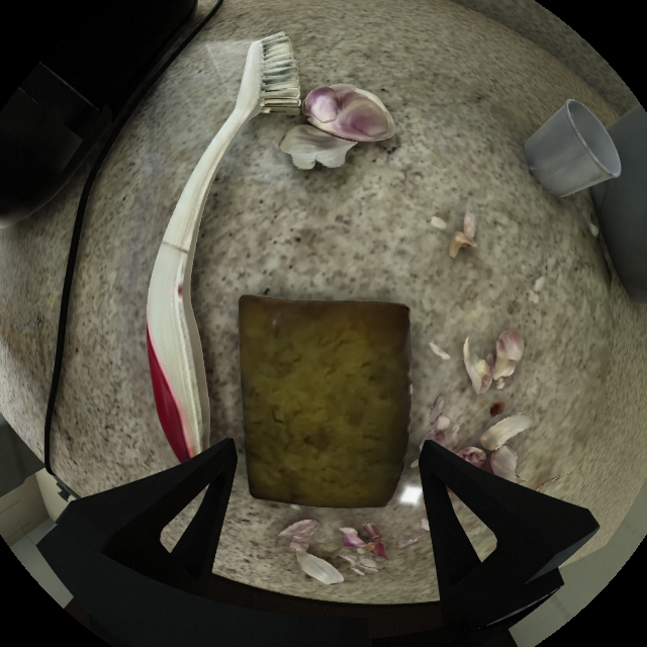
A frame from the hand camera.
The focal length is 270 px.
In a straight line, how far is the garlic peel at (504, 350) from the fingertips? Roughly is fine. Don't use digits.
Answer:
ten centimetres
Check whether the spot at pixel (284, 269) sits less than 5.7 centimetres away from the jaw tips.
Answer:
no
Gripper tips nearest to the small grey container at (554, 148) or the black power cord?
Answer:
the small grey container
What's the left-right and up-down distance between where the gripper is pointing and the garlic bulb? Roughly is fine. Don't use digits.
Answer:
right two centimetres, then up fifteen centimetres
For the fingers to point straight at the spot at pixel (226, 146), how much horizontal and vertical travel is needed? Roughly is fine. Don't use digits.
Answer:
left five centimetres, then up thirteen centimetres
